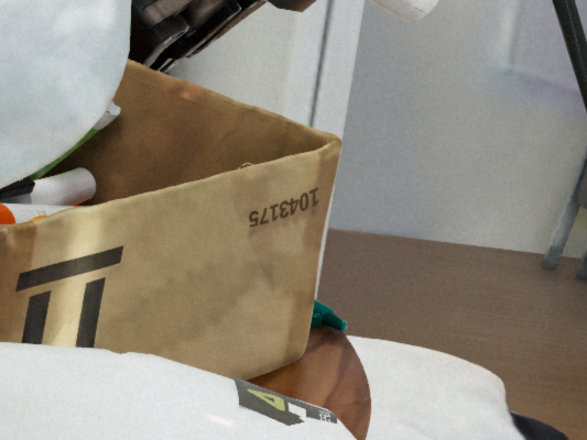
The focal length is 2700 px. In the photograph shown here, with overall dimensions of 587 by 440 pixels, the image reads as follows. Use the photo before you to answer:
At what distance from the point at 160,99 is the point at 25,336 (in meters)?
0.228

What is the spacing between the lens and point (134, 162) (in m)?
1.261

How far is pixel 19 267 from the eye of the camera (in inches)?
40.45

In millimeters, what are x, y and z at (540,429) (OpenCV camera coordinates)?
(218, 185, 2384)

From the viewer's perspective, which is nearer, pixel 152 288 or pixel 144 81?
pixel 152 288

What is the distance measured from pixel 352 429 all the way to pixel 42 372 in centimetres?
58.4

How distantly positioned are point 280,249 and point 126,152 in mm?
125

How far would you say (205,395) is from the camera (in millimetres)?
594

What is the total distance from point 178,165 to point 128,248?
0.560 feet

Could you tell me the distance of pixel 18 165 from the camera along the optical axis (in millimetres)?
628

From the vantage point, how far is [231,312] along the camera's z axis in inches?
45.55

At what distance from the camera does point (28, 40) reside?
596 mm

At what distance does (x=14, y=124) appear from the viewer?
0.609 m

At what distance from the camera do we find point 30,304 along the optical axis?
104.1cm

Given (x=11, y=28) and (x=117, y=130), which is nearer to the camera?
(x=11, y=28)

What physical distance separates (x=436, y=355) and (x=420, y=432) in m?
0.188

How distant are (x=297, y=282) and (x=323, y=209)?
3.4cm

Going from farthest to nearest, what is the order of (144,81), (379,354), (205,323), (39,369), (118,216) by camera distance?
(379,354), (144,81), (205,323), (118,216), (39,369)

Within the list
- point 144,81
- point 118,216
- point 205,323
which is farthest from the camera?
point 144,81

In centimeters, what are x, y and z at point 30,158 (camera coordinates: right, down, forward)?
(-6.1, -1.4, 62.8)

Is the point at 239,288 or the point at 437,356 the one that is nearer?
the point at 239,288

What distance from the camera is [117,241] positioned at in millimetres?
1072

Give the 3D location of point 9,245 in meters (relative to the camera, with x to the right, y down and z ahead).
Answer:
(-0.107, 0.010, 1.018)
